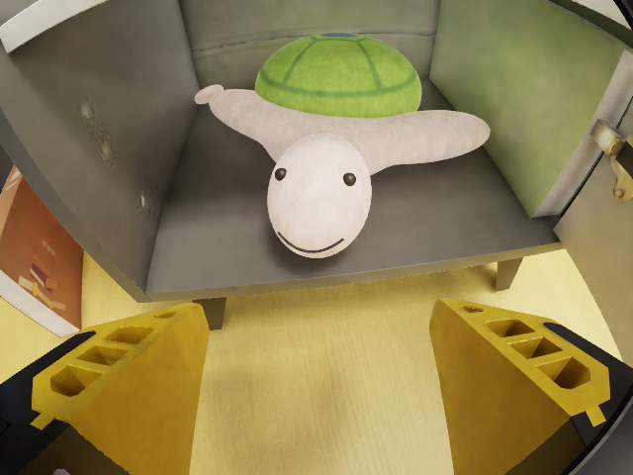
Lateral shift needed to align the end effector with the plush turtle toy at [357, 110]?
right by 3.1cm
Still short of the plush turtle toy after the jaws advance 40cm straight ahead?
no
Relative to my gripper, is the surface at [195, 90] on the left or the right?
left
how much further does the gripper need to advance to be level with the surface at [104, 201]
8.6cm
